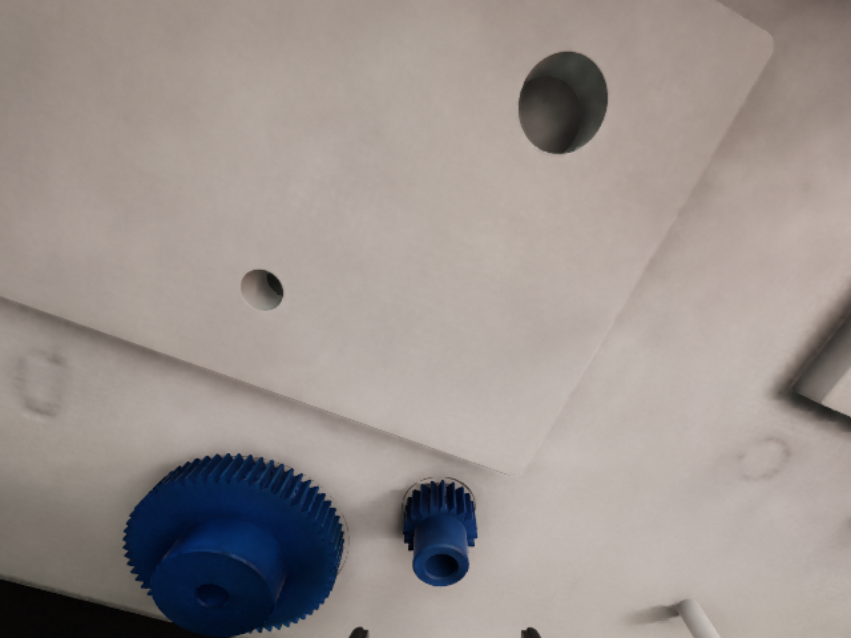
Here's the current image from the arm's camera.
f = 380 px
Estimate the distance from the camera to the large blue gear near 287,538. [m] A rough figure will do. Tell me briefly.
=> The camera is 0.11m from the large blue gear near 287,538.
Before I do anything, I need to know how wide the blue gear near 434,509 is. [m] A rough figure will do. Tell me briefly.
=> 0.02m wide.
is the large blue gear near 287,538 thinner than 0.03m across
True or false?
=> false
